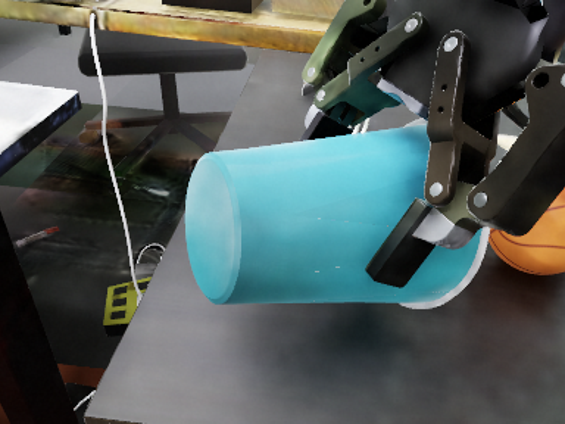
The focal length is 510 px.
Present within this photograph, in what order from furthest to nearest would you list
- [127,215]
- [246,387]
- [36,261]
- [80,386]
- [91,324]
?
1. [127,215]
2. [36,261]
3. [91,324]
4. [80,386]
5. [246,387]

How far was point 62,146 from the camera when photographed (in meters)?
1.84

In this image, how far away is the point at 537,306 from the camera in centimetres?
28.9

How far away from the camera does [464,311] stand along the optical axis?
0.935ft

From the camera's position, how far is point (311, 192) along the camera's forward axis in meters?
0.20

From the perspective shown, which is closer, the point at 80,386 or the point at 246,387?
the point at 246,387

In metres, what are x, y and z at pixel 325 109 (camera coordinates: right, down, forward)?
(0.022, -0.051, 0.252)

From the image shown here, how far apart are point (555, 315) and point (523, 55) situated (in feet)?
0.56

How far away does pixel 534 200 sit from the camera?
0.17 metres

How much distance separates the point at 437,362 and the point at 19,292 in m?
0.65

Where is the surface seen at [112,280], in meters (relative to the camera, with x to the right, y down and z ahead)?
(-0.432, 0.174, 1.325)

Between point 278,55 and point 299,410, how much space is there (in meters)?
0.47

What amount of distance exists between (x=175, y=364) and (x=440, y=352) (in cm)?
13.5

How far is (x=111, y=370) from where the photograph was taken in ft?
0.82

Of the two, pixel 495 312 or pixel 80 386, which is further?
pixel 80 386

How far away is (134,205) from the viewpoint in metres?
1.58

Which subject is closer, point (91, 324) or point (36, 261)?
point (91, 324)

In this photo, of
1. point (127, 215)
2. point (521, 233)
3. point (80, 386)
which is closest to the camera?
point (521, 233)

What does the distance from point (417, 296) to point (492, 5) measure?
0.432ft

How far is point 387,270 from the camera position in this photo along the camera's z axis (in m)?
0.20

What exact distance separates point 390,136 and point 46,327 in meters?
1.17

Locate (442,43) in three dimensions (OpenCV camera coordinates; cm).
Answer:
(6.2, -6.6, 19.6)

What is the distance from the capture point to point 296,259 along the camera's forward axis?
19.4 centimetres
